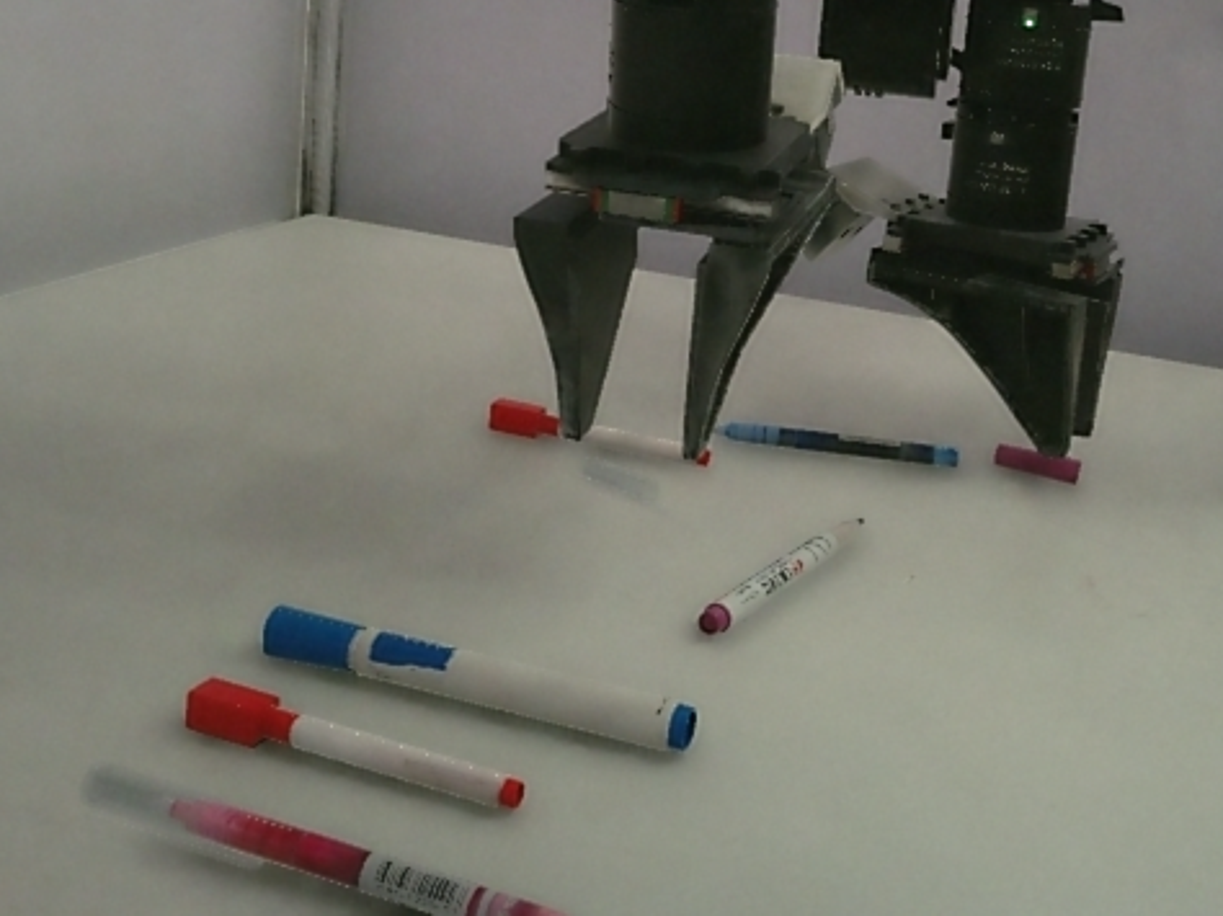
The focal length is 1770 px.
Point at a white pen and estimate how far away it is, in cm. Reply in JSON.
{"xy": [617, 718], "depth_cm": 53.8}
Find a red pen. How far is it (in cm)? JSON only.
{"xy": [442, 901], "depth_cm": 43.8}
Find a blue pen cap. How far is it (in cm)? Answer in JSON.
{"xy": [318, 643], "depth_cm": 56.4}
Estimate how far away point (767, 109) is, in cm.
61.7
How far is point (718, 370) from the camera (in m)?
0.597
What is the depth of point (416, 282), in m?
1.089
